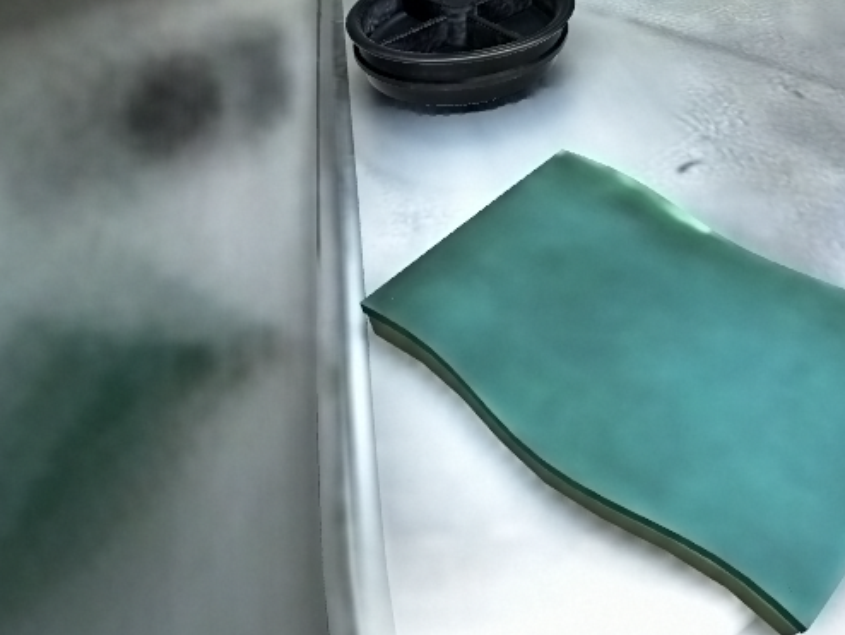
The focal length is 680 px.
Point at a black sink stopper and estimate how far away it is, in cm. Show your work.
Location: (472, 12)
Opposite edges: (347, 34), (567, 34)
Apparent span = 567 - 347 = 220 px
Actual span: about 7.6 cm
Depth = focal length * actual span / apparent span = 680 * 7.6 / 220 = 23.5 cm
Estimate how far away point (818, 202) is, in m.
0.175
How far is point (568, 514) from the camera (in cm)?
12.2
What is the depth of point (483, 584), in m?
0.114
